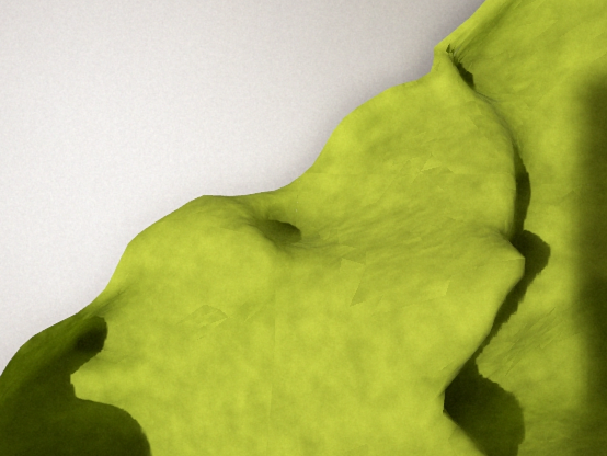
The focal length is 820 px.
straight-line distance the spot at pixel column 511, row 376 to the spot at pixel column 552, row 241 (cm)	1.6
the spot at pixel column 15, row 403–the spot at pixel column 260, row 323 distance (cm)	3.2
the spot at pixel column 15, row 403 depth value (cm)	9.7
